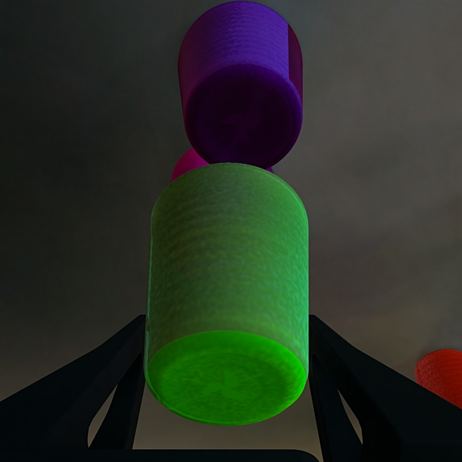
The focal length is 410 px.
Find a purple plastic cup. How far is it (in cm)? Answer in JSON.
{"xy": [253, 85], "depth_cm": 17.3}
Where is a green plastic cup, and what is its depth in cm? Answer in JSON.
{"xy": [218, 338], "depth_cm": 11.8}
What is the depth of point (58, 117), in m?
0.27
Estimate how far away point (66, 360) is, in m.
0.43
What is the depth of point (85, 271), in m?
0.35
